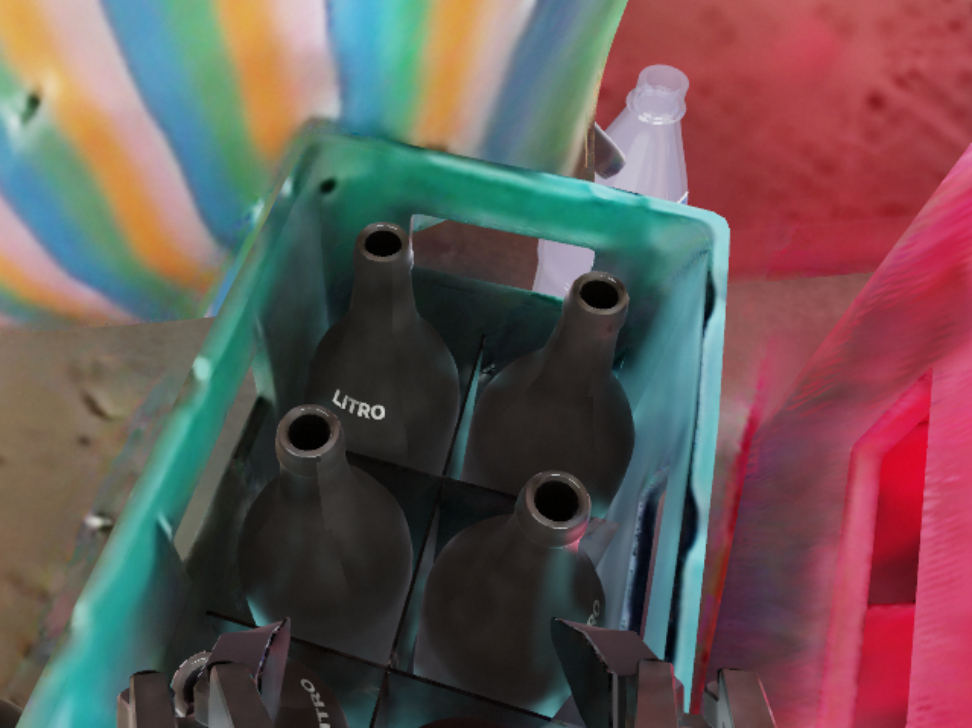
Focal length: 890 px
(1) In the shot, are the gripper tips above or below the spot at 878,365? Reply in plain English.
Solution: The gripper tips appear below the spot at 878,365 in the shot.
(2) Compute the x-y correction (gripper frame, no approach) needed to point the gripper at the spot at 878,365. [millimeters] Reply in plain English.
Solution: In the gripper frame, pointing the fingers straight at the spot at 878,365 calls for a shift of 243 mm right and 62 mm up.
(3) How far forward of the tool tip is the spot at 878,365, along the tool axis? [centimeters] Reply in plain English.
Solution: The fingertips would draw even with the spot at 878,365 after a forward move of 22.2 cm.
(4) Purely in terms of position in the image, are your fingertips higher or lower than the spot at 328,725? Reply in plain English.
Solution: The fingertips are higher in the image.
